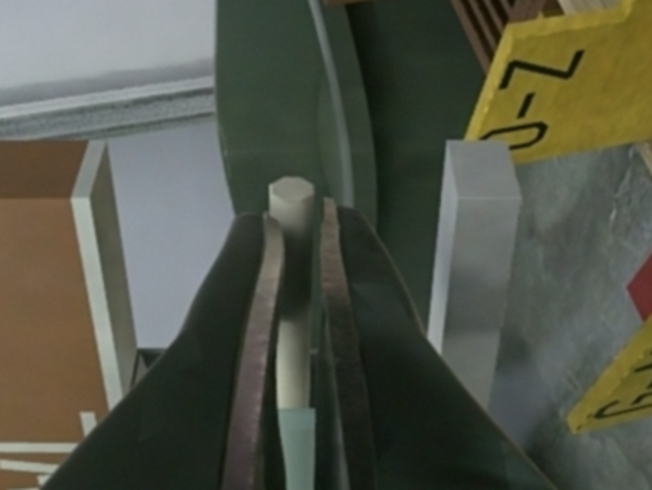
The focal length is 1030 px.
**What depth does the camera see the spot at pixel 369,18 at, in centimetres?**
Approx. 43.8 centimetres

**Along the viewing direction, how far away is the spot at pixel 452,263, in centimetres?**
Approx. 11.7 centimetres

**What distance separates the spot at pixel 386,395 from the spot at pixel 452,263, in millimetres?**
Approx. 32 millimetres

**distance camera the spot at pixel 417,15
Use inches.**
Approx. 17.5 inches

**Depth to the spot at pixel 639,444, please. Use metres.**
Approx. 0.398 metres

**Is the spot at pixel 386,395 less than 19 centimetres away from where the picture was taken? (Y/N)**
Y

